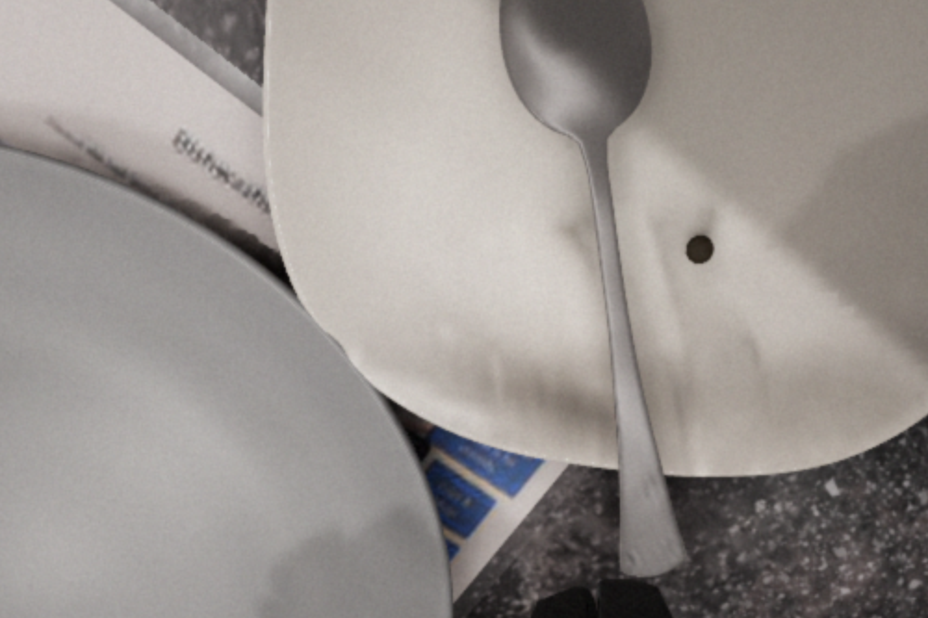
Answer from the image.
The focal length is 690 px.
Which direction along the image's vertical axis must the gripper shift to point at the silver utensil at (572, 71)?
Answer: Up
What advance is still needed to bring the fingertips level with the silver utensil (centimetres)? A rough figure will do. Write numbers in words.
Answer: Nine centimetres
